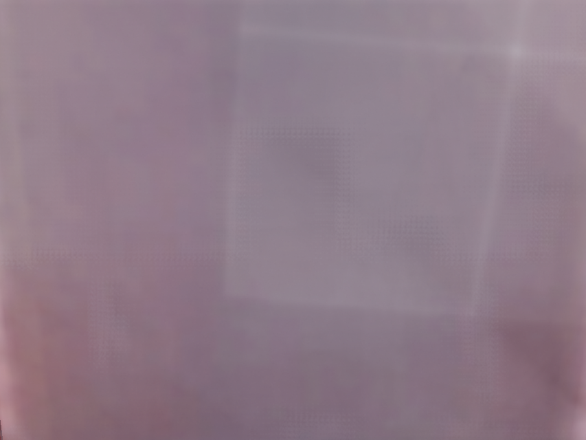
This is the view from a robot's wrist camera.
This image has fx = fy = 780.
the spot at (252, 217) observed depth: 9 cm
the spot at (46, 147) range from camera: 8 cm
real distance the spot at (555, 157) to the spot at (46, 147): 5 cm
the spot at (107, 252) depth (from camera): 9 cm
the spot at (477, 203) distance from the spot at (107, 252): 4 cm
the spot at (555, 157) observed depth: 8 cm
